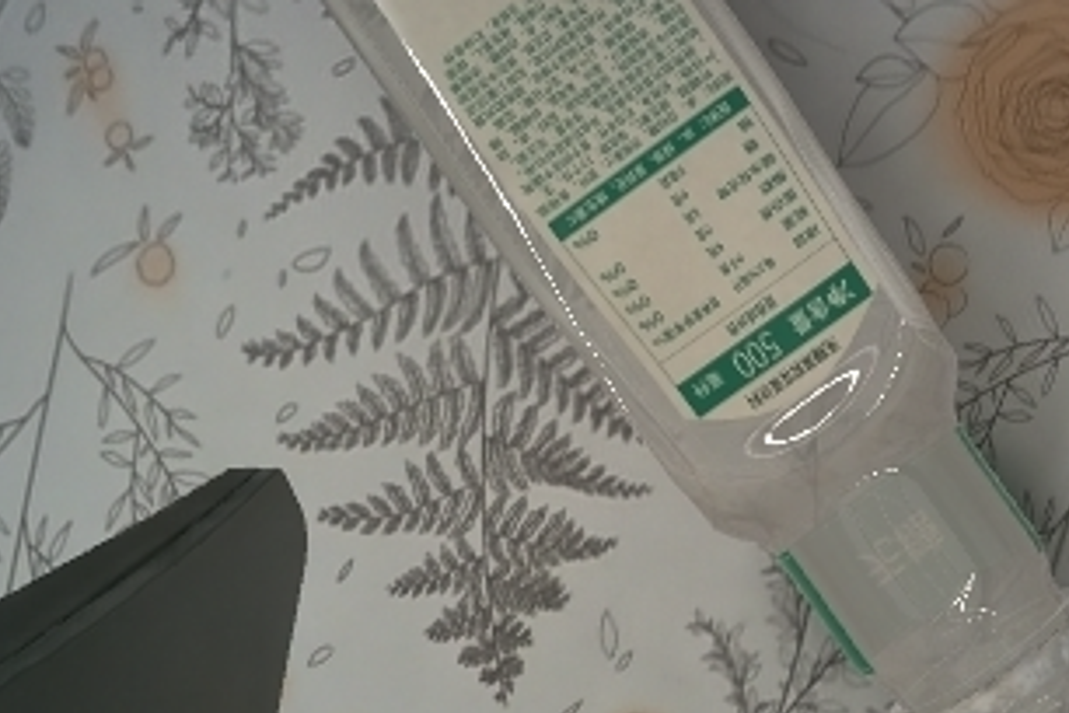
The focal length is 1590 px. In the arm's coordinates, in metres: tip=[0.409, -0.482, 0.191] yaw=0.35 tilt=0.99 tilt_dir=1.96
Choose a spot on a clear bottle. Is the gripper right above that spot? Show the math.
Clear bottle: pixel (958, 616)
Spot straight below the gripper: (792, 466)
Error right in the picture ≈ 0.029 m
Error up in the picture ≈ -0.026 m
Picture right, in the arm's axes = (cos(yaw), sin(yaw)) = (cos(0.35), sin(0.35)) = (0.939, 0.343)
Picture up, in the arm's axes = (-sin(yaw), cos(yaw)) = (-0.343, 0.939)
Move = error right × picture right + error up × picture up = 0.029 × (0.939, 0.343) + (-0.026) × (-0.343, 0.939) = (0.036, -0.014) m
New position = tip + move = (0.409, -0.482) + (0.036, -0.014) = (0.445, -0.496) m
Length of the move = √(0.036² + (-0.014)²) = 0.039 m
Lined up (within 0.02 m)? 0.039 ≥ 0.02, so no
